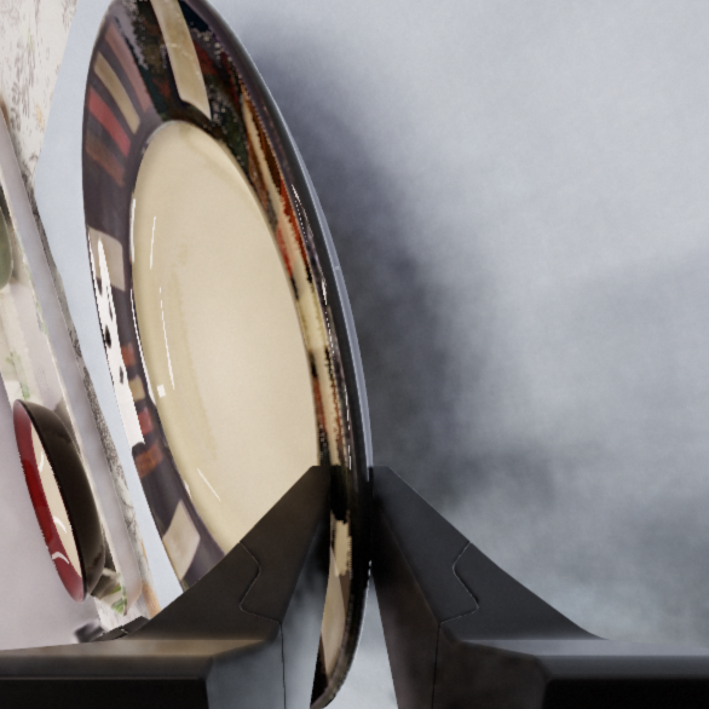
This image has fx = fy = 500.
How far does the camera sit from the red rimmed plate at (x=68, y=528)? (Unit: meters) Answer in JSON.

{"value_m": 0.531}

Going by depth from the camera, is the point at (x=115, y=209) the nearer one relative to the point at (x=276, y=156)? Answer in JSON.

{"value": false}

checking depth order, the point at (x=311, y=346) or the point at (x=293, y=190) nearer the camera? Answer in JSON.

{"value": "point at (x=293, y=190)"}

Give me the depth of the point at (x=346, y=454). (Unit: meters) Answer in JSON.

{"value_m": 0.085}

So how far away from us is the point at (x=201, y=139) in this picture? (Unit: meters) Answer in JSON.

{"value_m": 0.147}

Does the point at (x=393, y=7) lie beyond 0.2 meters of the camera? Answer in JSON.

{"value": false}

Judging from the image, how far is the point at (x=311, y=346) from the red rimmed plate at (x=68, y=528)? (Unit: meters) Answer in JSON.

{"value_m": 0.556}

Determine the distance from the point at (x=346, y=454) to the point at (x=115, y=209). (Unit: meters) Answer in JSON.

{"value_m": 0.186}

